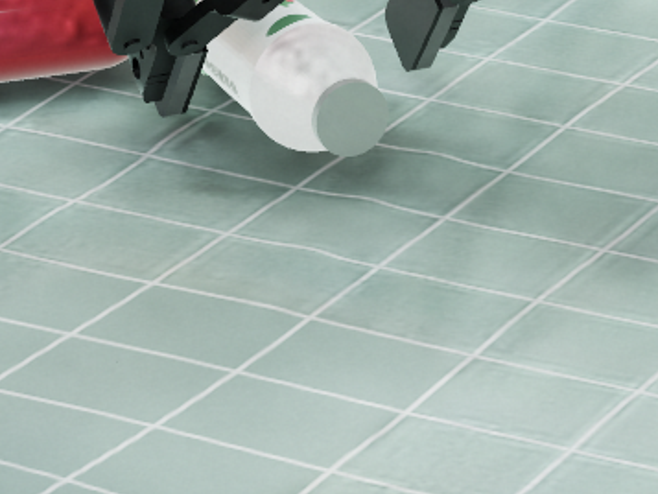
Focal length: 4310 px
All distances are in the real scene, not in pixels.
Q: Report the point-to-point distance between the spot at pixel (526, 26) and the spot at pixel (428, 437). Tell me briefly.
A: That's roughly 11.7 inches.
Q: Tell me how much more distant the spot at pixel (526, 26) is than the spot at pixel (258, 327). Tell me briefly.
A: The spot at pixel (526, 26) is farther by 8.3 inches.
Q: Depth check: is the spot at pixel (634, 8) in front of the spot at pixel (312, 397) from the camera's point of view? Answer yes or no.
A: No.
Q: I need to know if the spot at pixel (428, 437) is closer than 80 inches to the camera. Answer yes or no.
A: Yes.
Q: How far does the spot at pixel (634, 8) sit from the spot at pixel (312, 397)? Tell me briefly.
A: I get 12.0 inches.
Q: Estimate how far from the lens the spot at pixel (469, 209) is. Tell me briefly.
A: Estimated at 46.6 inches.
